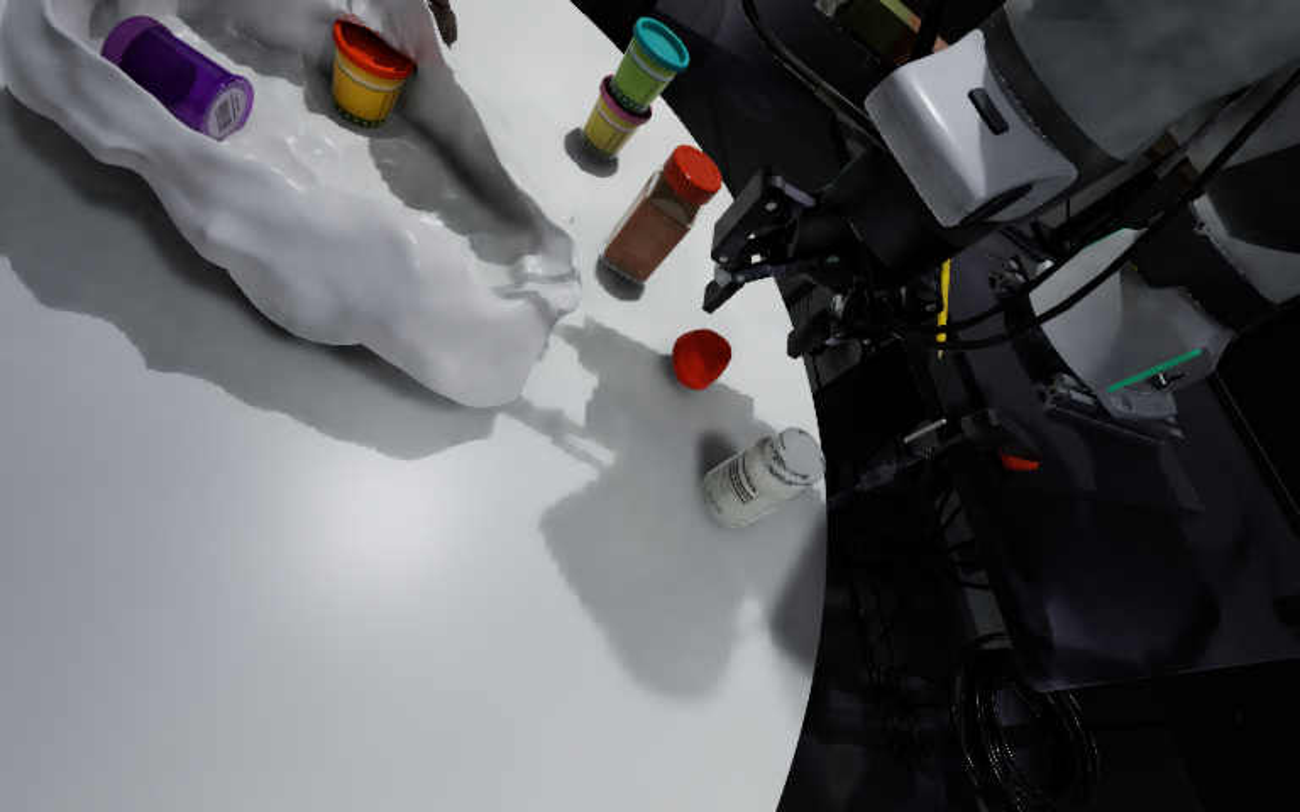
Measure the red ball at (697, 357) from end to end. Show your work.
True size ≈ 4.7 cm
Endpoints: (677, 378), (721, 334)
Apparent size = √((721 - 677)² + (378 - 334)²) = 62 px
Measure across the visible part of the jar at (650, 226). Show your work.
True size ≈ 5.1 cm
Endpoints: (626, 209), (677, 246)
Apparent size = √((677 - 626)² + (246 - 209)²) = 63 px
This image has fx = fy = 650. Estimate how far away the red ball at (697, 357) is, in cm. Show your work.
Depth = focal length × true size / apparent size = 650 × 4.7 / 62 = 49.3 cm
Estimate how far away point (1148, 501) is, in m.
0.652
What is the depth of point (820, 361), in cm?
189.3
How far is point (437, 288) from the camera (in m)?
0.316
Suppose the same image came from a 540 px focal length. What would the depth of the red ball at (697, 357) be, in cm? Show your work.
Depth = focal length × true size / apparent size = 540 × 4.7 / 62 = 40.9 cm
